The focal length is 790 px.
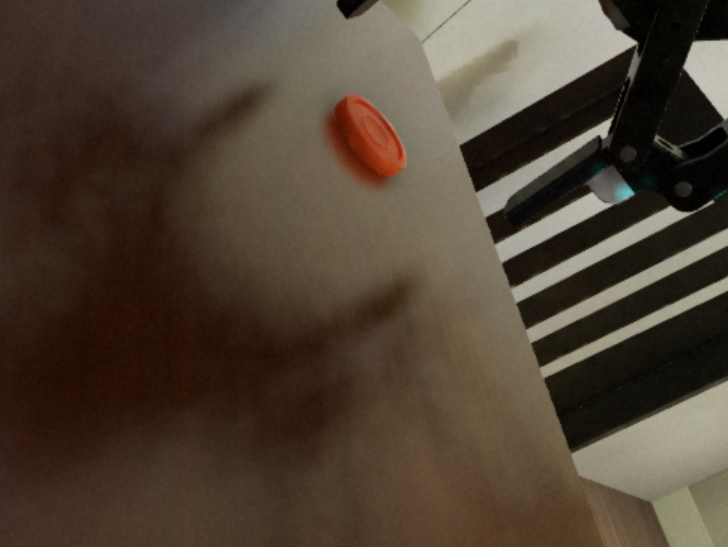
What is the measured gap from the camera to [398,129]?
297 mm

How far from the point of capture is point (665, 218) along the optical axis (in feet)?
4.31

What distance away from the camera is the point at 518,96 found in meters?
1.05

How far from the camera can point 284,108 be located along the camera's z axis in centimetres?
23.0

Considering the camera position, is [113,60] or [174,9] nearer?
[113,60]

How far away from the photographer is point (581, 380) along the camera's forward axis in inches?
29.01

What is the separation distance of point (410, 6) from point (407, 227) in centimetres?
72.7

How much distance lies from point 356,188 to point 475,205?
9.4 cm

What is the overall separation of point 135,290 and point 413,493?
2.97 inches

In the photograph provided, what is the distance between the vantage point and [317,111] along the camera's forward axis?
247mm

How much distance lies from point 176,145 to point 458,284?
11.5cm

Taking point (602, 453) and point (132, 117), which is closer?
point (132, 117)

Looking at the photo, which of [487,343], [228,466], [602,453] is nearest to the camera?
[228,466]

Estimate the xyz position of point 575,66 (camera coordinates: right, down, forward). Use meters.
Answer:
(0.281, -0.274, 1.024)

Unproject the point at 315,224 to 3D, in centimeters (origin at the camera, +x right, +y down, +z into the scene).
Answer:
(-1.2, -1.3, 20.7)

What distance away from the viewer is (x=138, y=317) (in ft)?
0.46

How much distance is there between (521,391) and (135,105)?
0.15 m

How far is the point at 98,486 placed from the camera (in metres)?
0.12

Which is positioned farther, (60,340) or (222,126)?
(222,126)

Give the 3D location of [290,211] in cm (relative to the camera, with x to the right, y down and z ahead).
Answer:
(-1.8, -1.6, 20.0)

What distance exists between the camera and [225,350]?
153 millimetres

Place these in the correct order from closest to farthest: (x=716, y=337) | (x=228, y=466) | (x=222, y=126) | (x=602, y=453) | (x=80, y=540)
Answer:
(x=80, y=540) < (x=228, y=466) < (x=222, y=126) < (x=716, y=337) < (x=602, y=453)

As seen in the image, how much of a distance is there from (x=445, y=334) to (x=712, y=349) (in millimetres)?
538
